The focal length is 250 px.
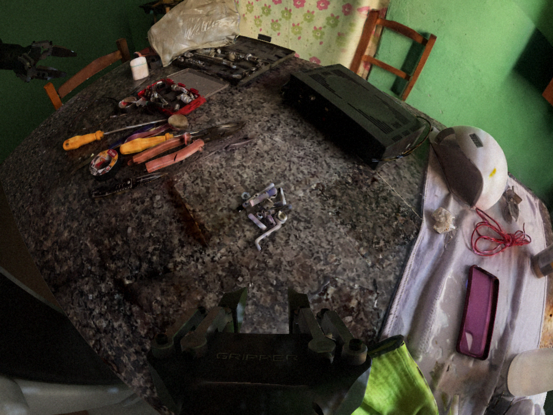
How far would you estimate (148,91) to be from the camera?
0.502 metres

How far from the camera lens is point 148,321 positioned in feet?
0.879

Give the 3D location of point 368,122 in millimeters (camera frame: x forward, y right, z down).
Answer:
(404, 163, -151)

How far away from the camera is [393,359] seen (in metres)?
0.239

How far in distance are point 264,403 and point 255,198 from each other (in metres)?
0.312

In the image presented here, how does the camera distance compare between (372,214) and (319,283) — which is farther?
(372,214)

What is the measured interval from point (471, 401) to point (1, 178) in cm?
110.5

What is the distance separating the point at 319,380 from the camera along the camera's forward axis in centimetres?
7.2

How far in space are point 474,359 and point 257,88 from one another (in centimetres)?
69.8

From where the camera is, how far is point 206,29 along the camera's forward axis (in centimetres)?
54.0

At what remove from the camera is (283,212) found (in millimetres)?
353

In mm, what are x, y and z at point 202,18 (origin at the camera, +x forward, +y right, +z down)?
(521, -204, -521)

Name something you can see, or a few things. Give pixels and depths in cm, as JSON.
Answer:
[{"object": "plastic bag", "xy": [187, 24], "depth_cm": 51.7}, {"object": "purple phone case", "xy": [476, 294], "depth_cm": 30.7}, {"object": "black tape roll", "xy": [114, 155], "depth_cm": 38.2}, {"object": "white dome", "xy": [481, 156], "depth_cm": 35.4}]

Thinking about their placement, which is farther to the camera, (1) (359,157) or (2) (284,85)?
(2) (284,85)

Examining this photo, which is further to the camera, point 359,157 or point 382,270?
point 359,157

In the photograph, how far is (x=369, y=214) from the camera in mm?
379

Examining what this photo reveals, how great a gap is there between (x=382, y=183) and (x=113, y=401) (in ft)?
2.720

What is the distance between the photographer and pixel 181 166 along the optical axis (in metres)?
0.402
